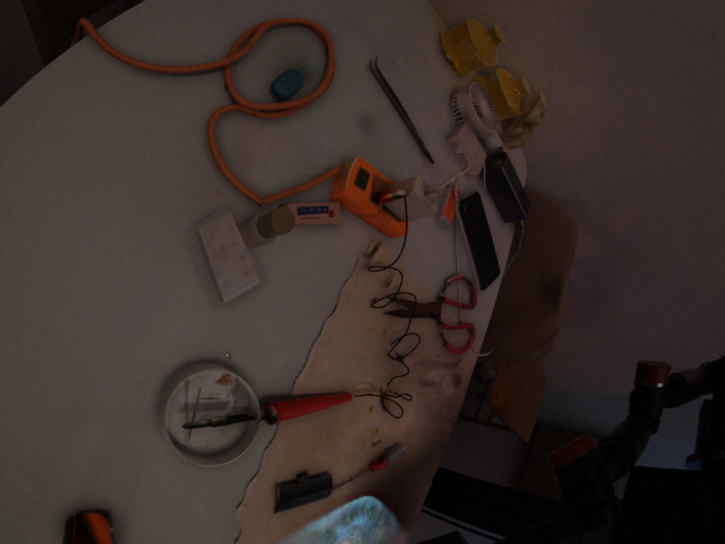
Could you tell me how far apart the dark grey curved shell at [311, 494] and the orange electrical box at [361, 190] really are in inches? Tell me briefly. roughly 13.1 inches
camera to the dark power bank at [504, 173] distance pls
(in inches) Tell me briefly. It's about 22.9 inches away.
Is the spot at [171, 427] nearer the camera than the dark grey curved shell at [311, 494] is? Yes.
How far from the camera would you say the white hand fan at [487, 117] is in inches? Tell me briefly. It's about 22.4 inches away.
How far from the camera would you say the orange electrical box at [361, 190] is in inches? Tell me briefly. Its depth is about 15.0 inches.
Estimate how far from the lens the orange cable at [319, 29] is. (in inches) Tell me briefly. About 14.7 inches.
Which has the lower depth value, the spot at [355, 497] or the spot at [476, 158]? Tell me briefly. Closer: the spot at [355, 497]
